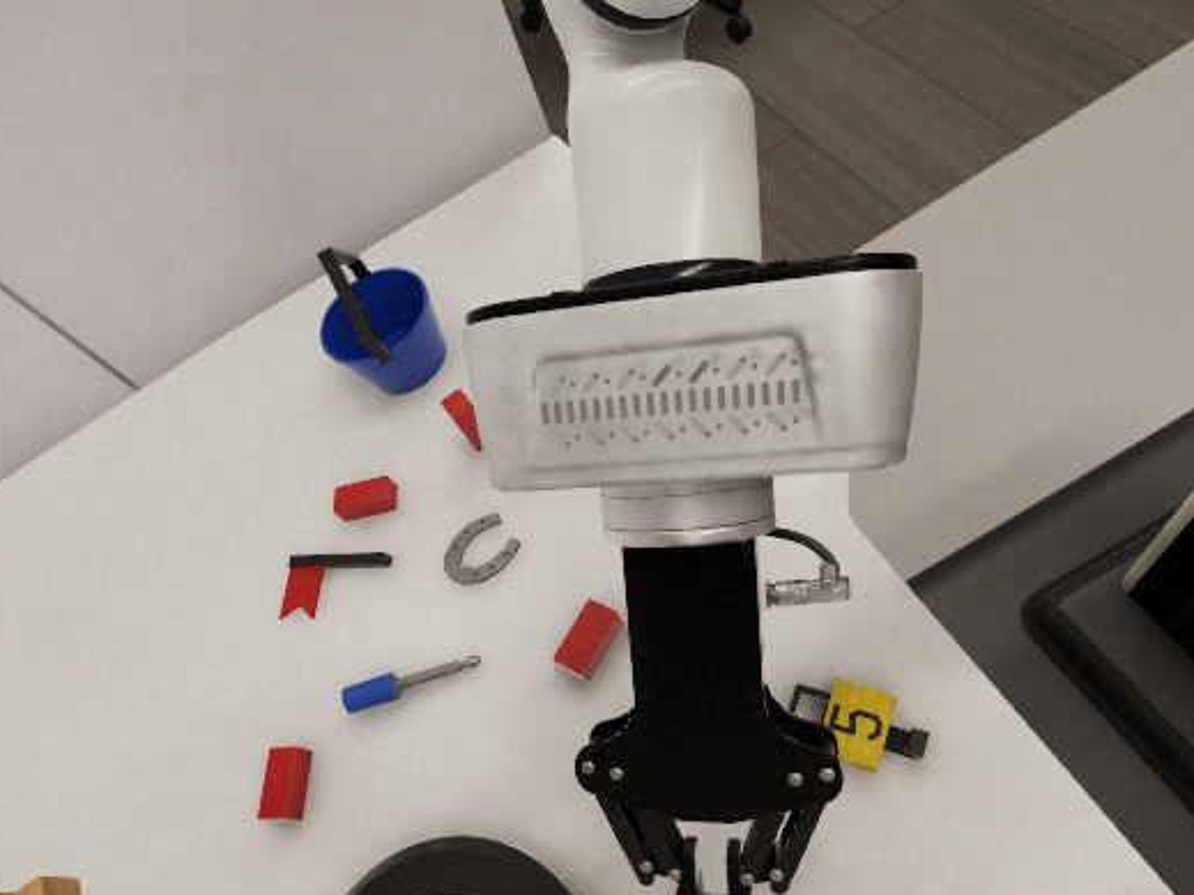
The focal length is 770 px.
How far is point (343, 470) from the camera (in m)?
0.547
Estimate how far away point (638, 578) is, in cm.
25.3
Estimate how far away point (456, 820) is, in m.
0.413
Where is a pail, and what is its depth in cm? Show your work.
Pixel: (389, 337)
Edge pixels: (381, 269), (384, 393)
Size in pixels = √((384 − 381)² + (393 − 269)²) = 124 px
Real size ≈ 8.9 cm
Depth = focal length × real size / size in pixels = 770 × 8.9 / 124 = 55.3 cm
